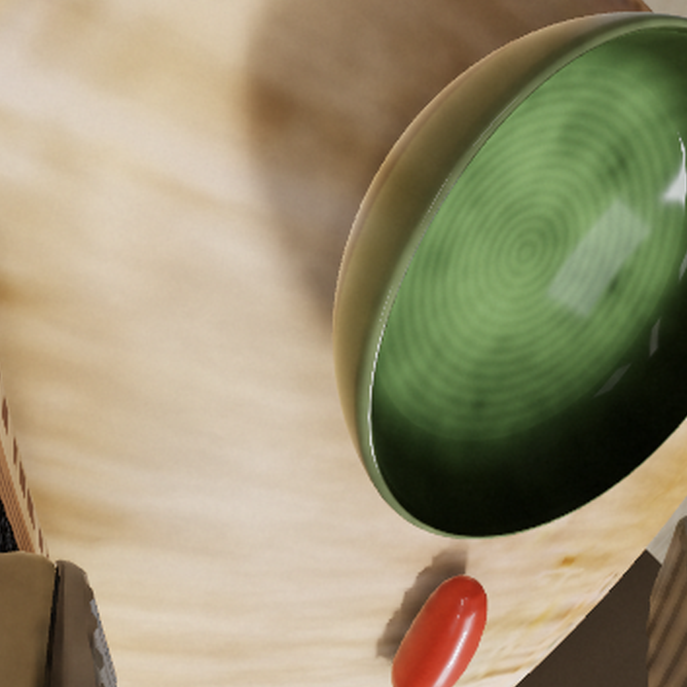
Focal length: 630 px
what depth is the surface at (512, 205) at
Tell me briefly.
Answer:
Depth: 21.5 cm.
Given the surface at (505, 526) and the red pepper near (423, 674), return the one closer to the camera. Tell me briefly.
Answer:
The surface at (505, 526).
How far into the scene is the green bowl near (588, 269), counting from the camera? Answer in a sentence.
Answer:
I'd say 24.7 cm.
The surface at (505, 248) nearer to the lens than the surface at (629, 80)? Return a boolean.
Answer:
false
From this vantage point, how far off is the surface at (491, 65)? Answer in a sentence.
Answer:
That's 14.5 cm.
Estimate the true distance between the surface at (491, 65) and the red pepper near (423, 674). Tell me briefly.
Answer:
approx 34.9 cm
Guess how far the surface at (633, 271) is from the lens. Tell me briefly.
Answer:
About 25.1 cm.
What's the as-the-crow-flies distance from the surface at (629, 80) to the green bowl near (588, 269)? Tell me briefly.
Answer:
Somewhere around 8.2 cm.
